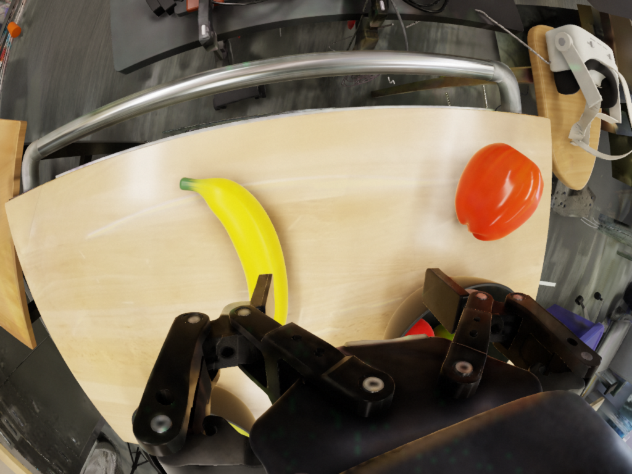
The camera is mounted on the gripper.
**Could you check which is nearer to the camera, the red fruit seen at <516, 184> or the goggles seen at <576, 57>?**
The red fruit is closer.

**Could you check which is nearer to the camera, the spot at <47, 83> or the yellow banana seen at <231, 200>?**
The yellow banana seen at <231, 200> is closer.

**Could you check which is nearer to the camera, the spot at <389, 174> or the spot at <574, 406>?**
The spot at <574, 406> is closer.

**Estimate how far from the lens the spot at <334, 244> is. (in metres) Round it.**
Roughly 0.25m from the viewpoint.

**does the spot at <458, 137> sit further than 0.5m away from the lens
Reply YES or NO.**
NO.

